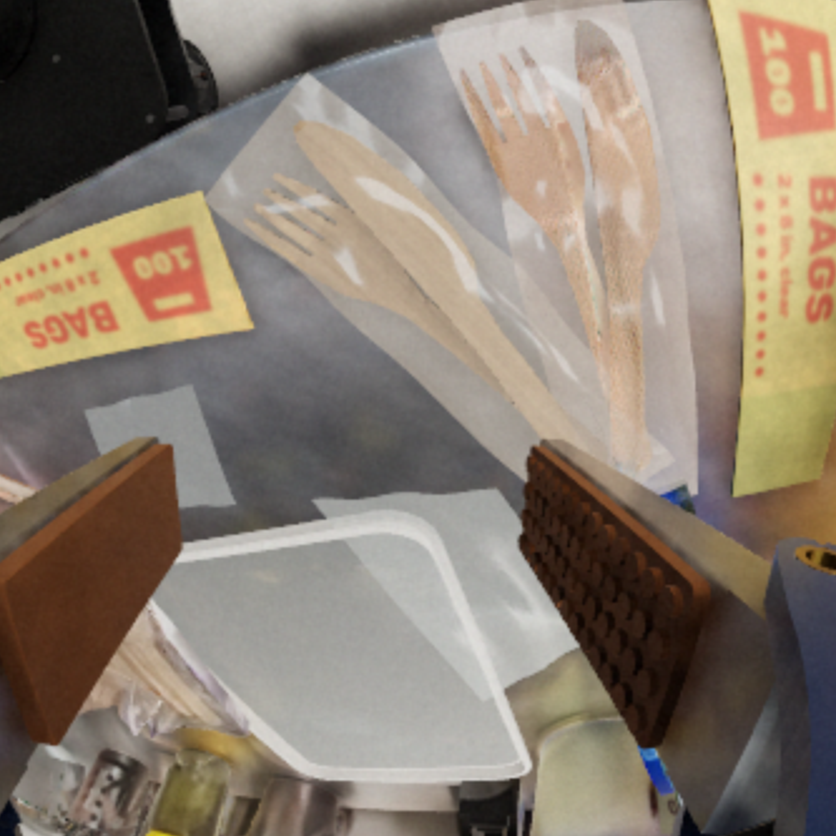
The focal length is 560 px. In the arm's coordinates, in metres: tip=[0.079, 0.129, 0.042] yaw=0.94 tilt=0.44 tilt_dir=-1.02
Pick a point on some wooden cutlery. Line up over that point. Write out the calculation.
Wooden cutlery: at (591, 247)
Spot straight below the gripper: (405, 299)
Error right in the image ≈ 0.055 m
Error up in the image ≈ 0.025 m
Image right, in the arm's axes = (cos(yaw), sin(yaw)) = (cos(0.94), sin(0.94)) = (0.590, 0.808)
Image up, in the arm's axes = (-sin(yaw), cos(yaw)) = (-0.808, 0.590)
Move = error right * image right + error up * image up = 0.055 * (0.590, 0.808) + 0.025 * (-0.808, 0.590) = (0.012, 0.059) m
Goal = tip + move = (0.079, 0.129) + (0.012, 0.059) = (0.091, 0.188) m
Distance to move = sqrt(0.012^2 + 0.059^2) = 0.060 m
Lined up already (within 0.02 m)? 0.060 >= 0.02, so no
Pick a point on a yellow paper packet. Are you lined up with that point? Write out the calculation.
Yellow paper packet: at (787, 53)
Spot straight below the gripper: (405, 299)
Error right in the image ≈ 0.108 m
Error up in the image ≈ 0.103 m
Image right, in the arm's axes = (cos(yaw), sin(yaw)) = (cos(0.94), sin(0.94)) = (0.590, 0.808)
Image up, in the arm's axes = (-sin(yaw), cos(yaw)) = (-0.808, 0.590)
Move = error right * image right + error up * image up = 0.108 * (0.590, 0.808) + 0.103 * (-0.808, 0.590) = (-0.020, 0.148) m
Goal = tip + move = (0.079, 0.129) + (-0.020, 0.148) = (0.059, 0.277) m
Distance to move = sqrt((-0.020)^2 + 0.148^2) = 0.149 m
Lined up (within 0.02 m)? 0.149 >= 0.02, so no
